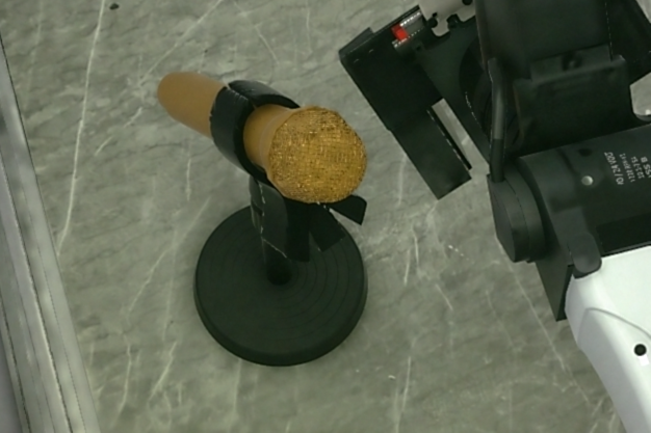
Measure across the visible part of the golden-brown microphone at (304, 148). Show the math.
Physical size ≈ 4.9 cm
Edges: (303, 202), (306, 106)
Size in the image = √((306 − 303)² + (202 − 106)²) = 96 px
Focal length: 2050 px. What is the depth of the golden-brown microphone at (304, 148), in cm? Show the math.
Depth = focal length × physical size ÷ size in the image = 2050 × 4.9 ÷ 96 = 104.6 cm
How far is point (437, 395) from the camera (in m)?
1.276
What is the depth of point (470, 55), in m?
1.002
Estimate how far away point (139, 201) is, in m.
1.343
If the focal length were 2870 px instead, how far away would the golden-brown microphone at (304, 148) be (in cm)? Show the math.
Depth = focal length × physical size ÷ size in the image = 2870 × 4.9 ÷ 96 = 146.5 cm
